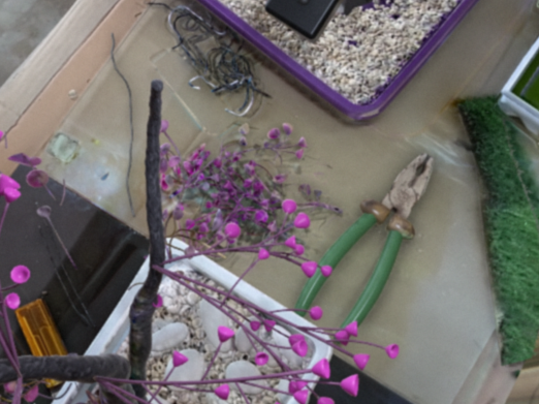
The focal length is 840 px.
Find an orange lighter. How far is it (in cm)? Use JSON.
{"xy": [39, 324], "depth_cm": 67.5}
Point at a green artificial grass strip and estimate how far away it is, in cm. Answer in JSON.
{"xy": [527, 284], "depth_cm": 72.9}
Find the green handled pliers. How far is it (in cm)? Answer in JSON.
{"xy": [403, 189], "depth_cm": 73.2}
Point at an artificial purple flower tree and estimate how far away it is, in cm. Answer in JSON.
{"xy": [125, 374], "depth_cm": 42.2}
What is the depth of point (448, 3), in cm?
77.6
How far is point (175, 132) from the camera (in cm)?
73.9
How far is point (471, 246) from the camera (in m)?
0.74
